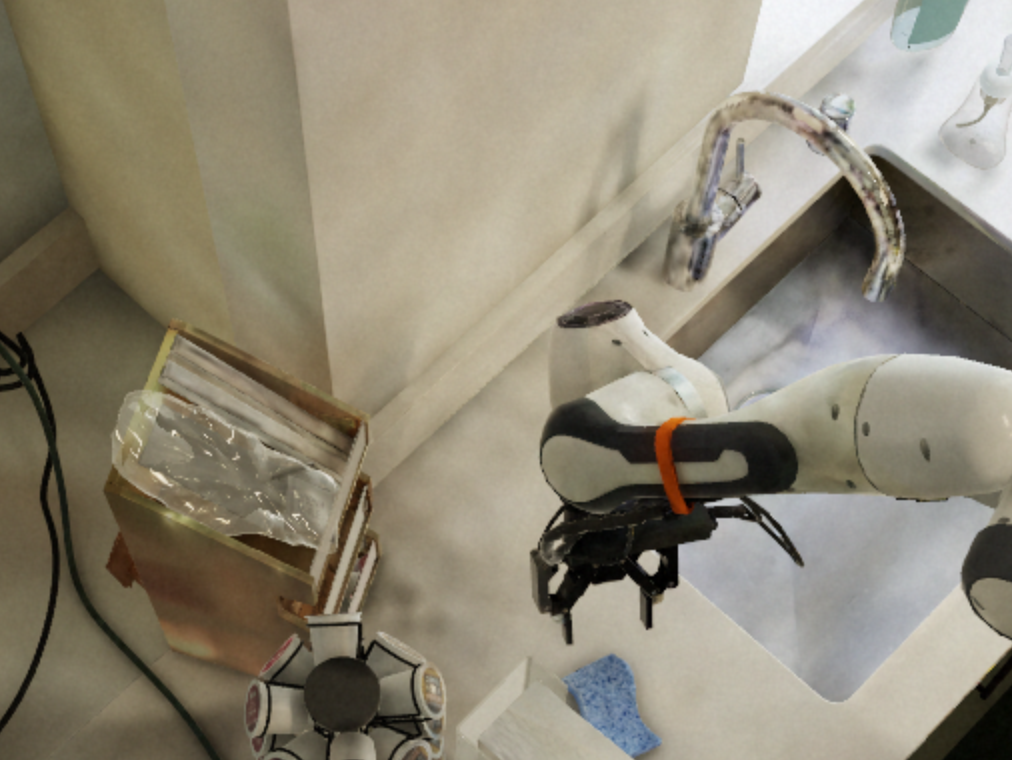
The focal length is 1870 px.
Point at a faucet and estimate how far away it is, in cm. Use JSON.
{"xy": [689, 259], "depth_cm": 203.5}
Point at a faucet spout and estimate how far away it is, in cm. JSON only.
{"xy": [715, 159], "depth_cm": 188.4}
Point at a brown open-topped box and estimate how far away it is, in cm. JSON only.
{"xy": [249, 577], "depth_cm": 166.5}
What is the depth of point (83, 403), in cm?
206.9
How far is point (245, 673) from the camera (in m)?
1.945
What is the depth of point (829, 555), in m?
2.158
